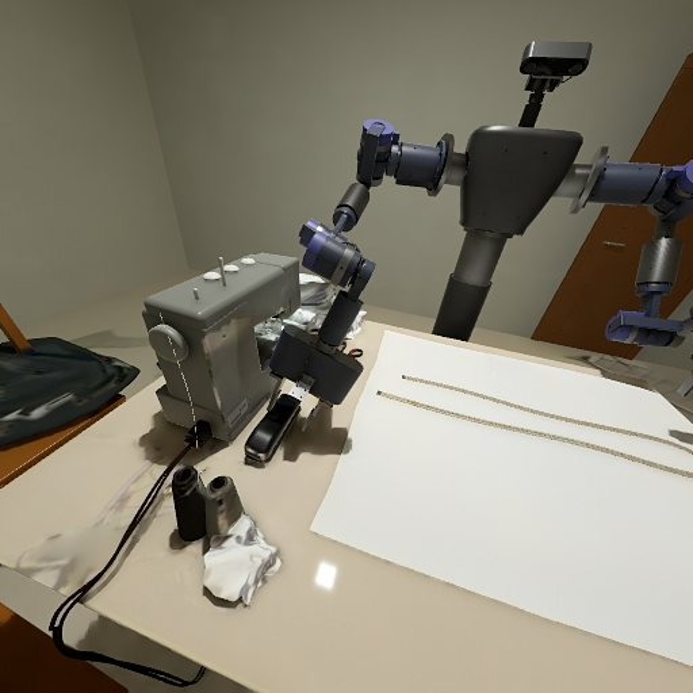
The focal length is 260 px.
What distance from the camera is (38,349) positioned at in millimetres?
1102

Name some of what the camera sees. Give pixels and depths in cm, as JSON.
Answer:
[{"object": "white sheet", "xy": [528, 523], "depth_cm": 45.2}, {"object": "grey sewing machine", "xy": [234, 358], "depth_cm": 47.6}, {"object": "black cable", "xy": [66, 653], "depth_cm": 32.6}, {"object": "black rounded block", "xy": [263, 436], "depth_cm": 49.4}, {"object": "white fabric scraps", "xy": [238, 552], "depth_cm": 35.8}, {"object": "dark thread cone", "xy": [186, 510], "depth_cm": 35.9}]

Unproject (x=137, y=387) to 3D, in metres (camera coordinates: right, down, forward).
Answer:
(-1.355, 0.268, 1.712)

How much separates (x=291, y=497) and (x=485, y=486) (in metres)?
0.359

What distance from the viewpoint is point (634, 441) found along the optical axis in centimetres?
63.2

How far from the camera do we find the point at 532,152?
74.1 centimetres

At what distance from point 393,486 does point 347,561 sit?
0.463 feet

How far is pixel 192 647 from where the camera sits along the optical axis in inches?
11.90

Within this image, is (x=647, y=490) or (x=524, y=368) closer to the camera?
(x=647, y=490)

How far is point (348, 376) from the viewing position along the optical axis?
461 millimetres

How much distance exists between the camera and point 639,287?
77.7 cm

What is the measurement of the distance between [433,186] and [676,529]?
0.991m

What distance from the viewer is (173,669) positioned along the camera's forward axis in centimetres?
79.0

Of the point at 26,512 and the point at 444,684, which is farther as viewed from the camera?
the point at 26,512

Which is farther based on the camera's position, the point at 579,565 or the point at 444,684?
the point at 579,565

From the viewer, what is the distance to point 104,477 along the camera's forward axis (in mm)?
449

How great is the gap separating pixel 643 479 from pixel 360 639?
64.3 cm

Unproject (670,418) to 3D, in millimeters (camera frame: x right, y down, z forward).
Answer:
(877, 196, 715)
